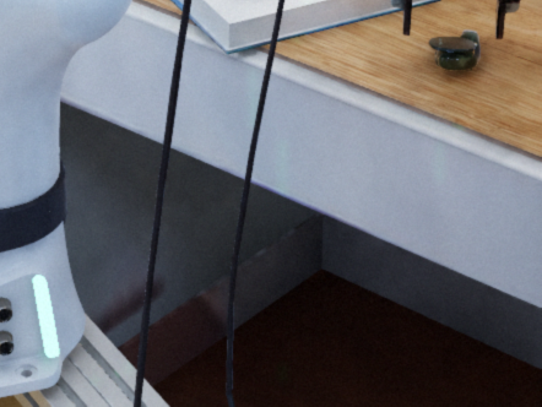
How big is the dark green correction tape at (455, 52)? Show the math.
Actual span: about 4.5 cm
Opposite edges: (434, 58), (480, 46)
Apparent span = sqrt((480 - 434)^2 + (58 - 46)^2) = 48 px
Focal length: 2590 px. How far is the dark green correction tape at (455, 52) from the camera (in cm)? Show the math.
Depth = focal length * actual span / apparent span = 2590 * 4.5 / 48 = 242.8 cm
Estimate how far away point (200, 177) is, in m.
3.15
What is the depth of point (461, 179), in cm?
232.5
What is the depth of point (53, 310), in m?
1.94
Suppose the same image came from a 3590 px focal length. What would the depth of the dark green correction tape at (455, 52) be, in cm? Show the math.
Depth = focal length * actual span / apparent span = 3590 * 4.5 / 48 = 336.6 cm
